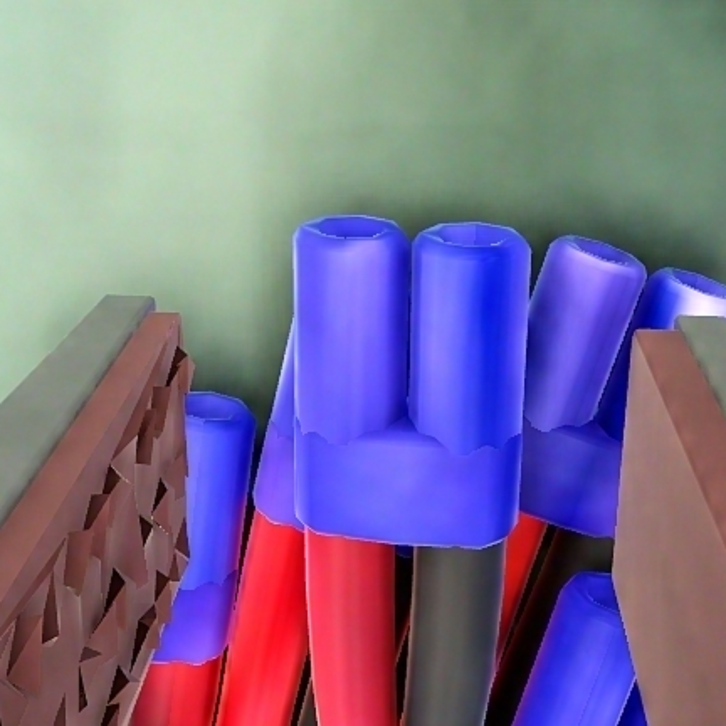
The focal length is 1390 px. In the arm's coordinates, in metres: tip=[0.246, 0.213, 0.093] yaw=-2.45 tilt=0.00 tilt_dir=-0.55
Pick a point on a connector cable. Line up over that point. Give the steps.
Connector cable: pixel (357, 439)
Going straight down, the gripper lands at: (414, 383)
Error right in the image ≈ -0.005 m
Error up in the image ≈ -0.004 m
Image right, in the arm's axes = (cos(yaw), sin(yaw)) = (cos(-2.45), sin(-2.45)) = (-0.770, -0.638)
Image up, in the arm's axes = (-sin(yaw), cos(yaw)) = (0.638, -0.770)
Move = error right × image right + error up × image up = -0.005 × (-0.770, -0.638) + (-0.004) × (0.638, -0.770) = (0.001, 0.006) m
Target = tip + move = (0.246, 0.213) + (0.001, 0.006) = (0.247, 0.219) m
Length of the move = √(0.001² + 0.006²) = 0.006 m
Lined up already (within 0.02 m)? 0.006 < 0.02, so yes
